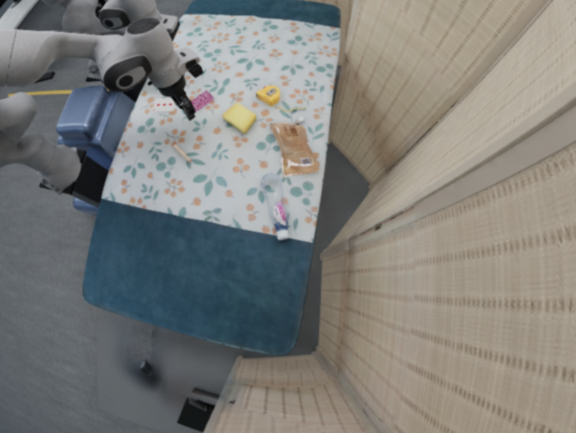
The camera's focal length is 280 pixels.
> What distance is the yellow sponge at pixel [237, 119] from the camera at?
820 millimeters
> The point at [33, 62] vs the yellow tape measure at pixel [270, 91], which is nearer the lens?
the point at [33, 62]
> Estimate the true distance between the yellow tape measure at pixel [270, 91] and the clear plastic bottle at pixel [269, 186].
332 millimeters
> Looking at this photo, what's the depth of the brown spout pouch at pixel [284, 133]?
825 millimeters
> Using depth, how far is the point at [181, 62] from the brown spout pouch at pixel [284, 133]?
378 millimeters
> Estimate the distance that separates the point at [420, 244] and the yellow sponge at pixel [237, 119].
639 millimeters
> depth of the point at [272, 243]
768 millimeters
